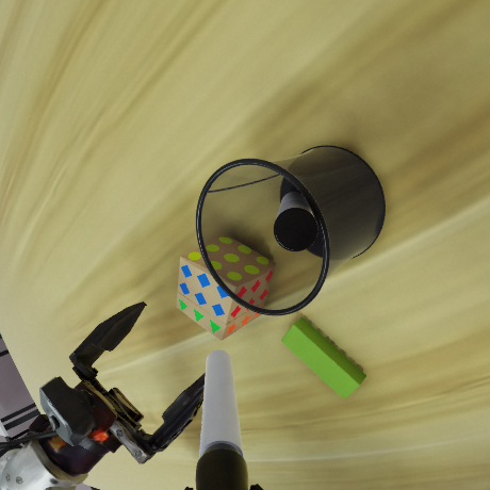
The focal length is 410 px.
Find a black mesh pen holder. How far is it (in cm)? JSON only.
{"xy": [287, 284], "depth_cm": 24.8}
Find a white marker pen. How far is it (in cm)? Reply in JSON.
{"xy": [217, 437], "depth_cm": 11.7}
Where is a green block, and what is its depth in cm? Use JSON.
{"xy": [336, 363], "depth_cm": 29.0}
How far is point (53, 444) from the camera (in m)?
0.248
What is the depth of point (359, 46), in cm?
23.9
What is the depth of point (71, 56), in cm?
46.4
